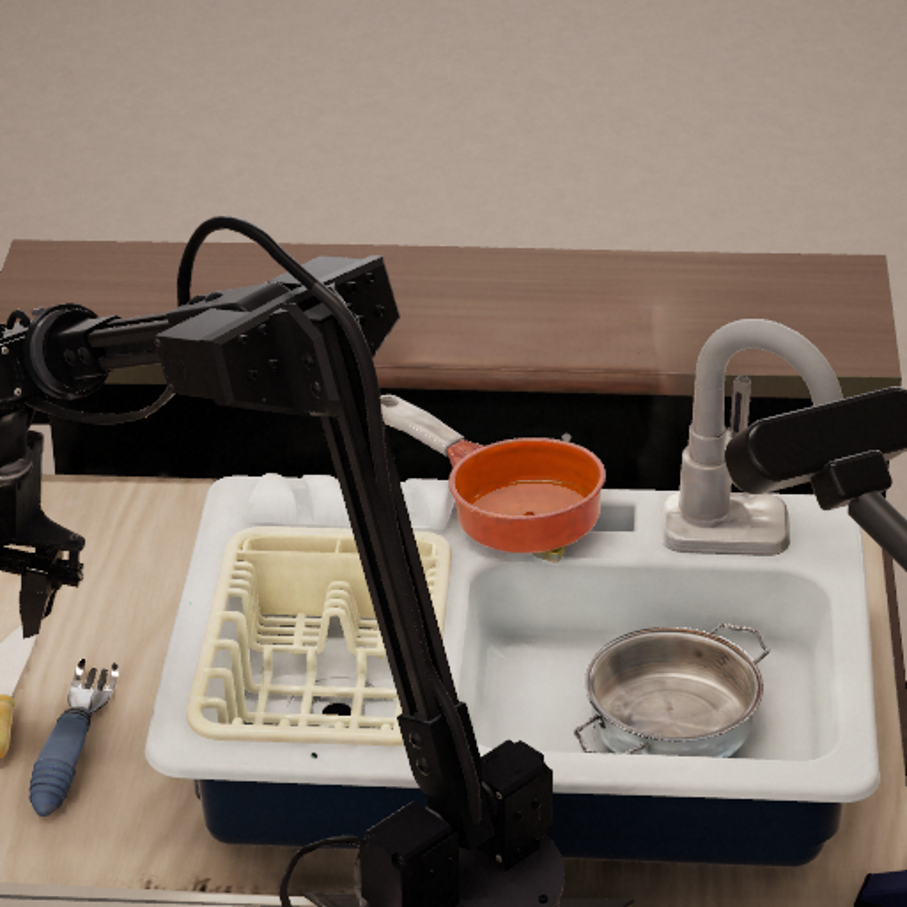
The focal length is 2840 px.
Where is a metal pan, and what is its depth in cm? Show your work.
Position in the image: (711, 695)
Edge pixels: (584, 685), (763, 692)
Span in the image = √((763 − 584)² + (692 − 685)²) = 179 px
Real span ≈ 10.0 cm
Depth = focal length × real span ÷ span in the image = 2840 × 10.0 ÷ 179 = 158.7 cm
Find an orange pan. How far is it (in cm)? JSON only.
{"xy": [505, 477], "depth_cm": 171.3}
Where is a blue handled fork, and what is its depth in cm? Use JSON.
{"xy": [62, 743], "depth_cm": 162.4}
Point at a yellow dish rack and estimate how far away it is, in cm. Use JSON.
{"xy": [335, 583], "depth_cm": 164.7}
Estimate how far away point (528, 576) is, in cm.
166.3
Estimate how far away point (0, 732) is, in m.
1.638
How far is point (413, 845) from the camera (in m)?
1.329
